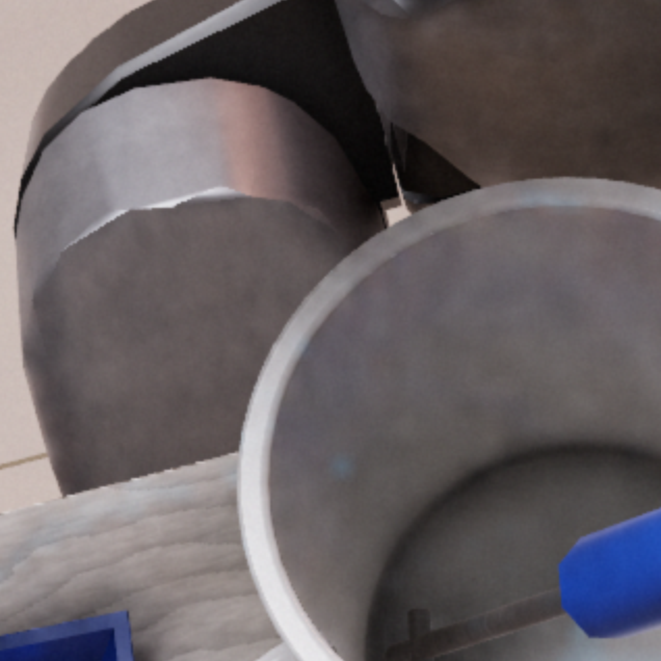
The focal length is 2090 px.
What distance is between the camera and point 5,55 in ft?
4.546

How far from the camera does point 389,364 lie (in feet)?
1.075

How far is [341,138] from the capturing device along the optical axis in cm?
51.1

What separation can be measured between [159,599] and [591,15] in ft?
0.518

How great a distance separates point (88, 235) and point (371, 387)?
0.553 ft

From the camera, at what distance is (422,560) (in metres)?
0.370

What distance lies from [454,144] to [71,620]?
0.504ft

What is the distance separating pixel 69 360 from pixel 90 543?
11.2 centimetres

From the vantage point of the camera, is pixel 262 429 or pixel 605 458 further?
pixel 605 458

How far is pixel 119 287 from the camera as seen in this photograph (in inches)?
19.06

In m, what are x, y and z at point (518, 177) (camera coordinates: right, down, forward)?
(0.044, -0.035, 0.486)

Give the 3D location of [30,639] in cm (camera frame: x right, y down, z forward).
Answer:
(-5.3, 5.5, 36.9)

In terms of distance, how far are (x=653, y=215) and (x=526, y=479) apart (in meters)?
0.085

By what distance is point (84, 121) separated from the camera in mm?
500

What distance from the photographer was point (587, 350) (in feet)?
1.127

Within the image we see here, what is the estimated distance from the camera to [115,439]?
49.8 cm

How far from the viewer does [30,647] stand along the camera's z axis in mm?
369

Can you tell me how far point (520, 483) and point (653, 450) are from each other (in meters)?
0.024

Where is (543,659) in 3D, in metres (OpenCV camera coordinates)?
(0.037, 0.057, 0.358)
